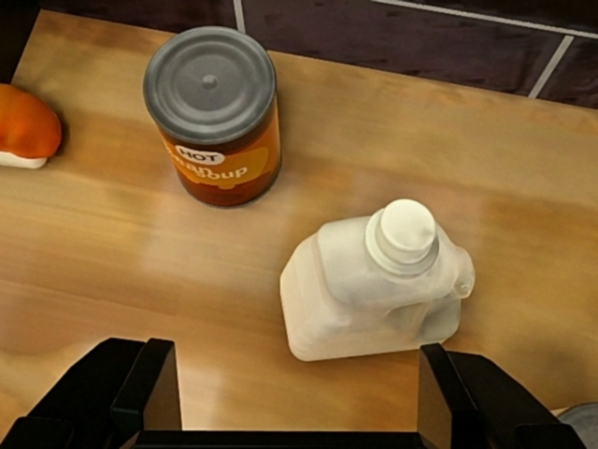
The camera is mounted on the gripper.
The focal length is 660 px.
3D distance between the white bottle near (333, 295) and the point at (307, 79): 5 inches.
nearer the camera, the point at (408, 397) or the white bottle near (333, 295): The white bottle near (333, 295).
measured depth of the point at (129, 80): 11 inches.
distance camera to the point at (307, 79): 11 inches.
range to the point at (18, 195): 10 inches.
